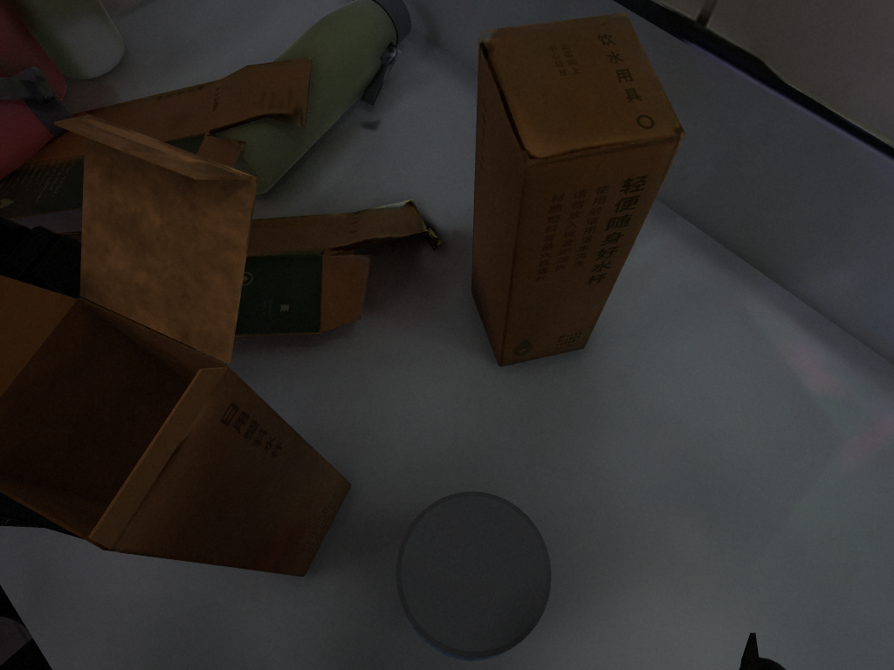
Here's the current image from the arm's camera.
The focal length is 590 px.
Input: how far is the cardboard box at pixel (295, 292) from the standing brown box at pixel (559, 194) in real life
Output: Looks like 0.213 m.
Input: Depth-wise, the standing brown box at pixel (559, 194) or the cardboard box at pixel (295, 292): which comes first?
Output: The standing brown box, it seems.
Input: How wide should I open the fingers to get around the water bottle at pixel (471, 537)?
Output: Just about 0.043 m.
Input: What is the depth value of the brown cardboard box at pixel (206, 488)?
Output: Close to 0.199 m.
